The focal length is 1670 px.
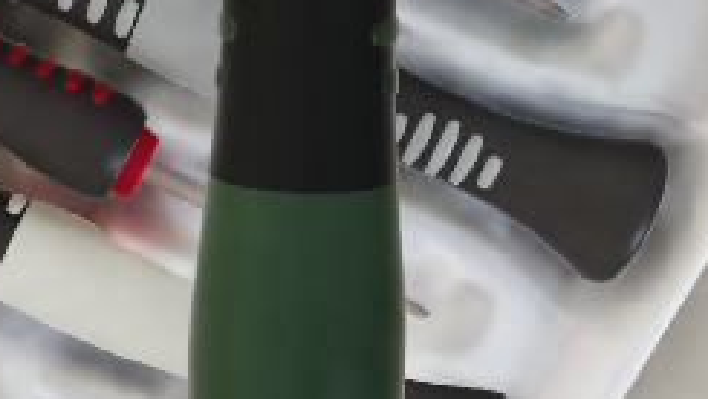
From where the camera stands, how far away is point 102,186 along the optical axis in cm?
19.0

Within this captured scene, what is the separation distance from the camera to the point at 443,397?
0.20m

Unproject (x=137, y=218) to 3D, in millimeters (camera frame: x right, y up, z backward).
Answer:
(-26, -2, -198)

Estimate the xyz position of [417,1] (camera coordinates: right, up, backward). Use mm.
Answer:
(7, 23, -194)

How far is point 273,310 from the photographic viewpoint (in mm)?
95

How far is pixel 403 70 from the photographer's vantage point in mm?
192

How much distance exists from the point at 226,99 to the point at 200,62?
3.60 inches

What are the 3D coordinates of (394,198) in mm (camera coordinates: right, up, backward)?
(2, 0, -98)

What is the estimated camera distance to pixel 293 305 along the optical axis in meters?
0.10

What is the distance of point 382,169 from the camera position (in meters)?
0.10

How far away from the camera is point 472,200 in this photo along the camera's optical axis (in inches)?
7.98

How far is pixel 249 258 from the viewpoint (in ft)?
0.31

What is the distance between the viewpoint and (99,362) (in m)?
0.20
